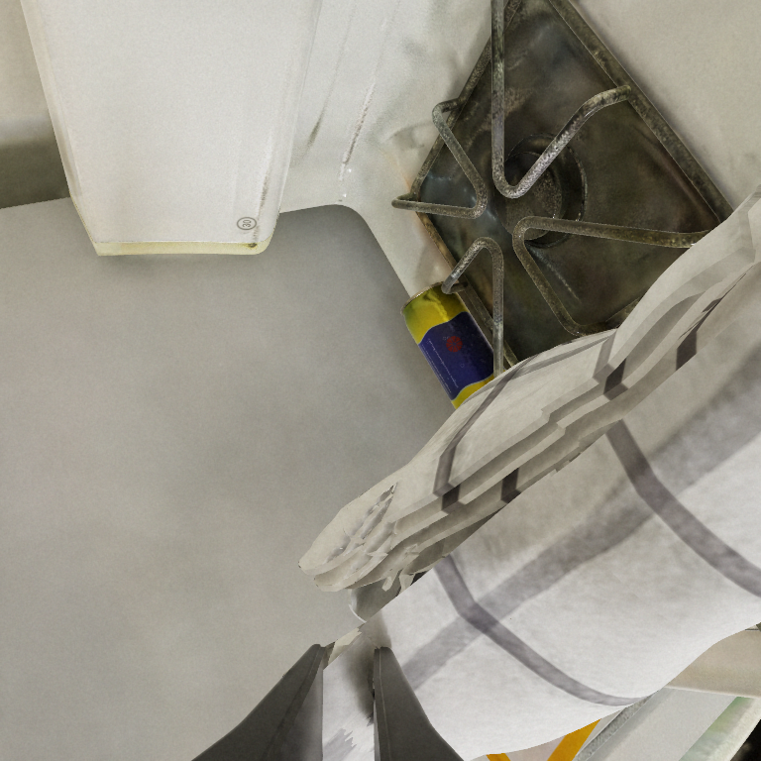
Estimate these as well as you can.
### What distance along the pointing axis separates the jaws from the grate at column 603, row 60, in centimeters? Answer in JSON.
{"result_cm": 30.4}

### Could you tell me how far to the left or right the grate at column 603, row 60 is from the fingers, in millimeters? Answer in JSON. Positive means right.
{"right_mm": 138}

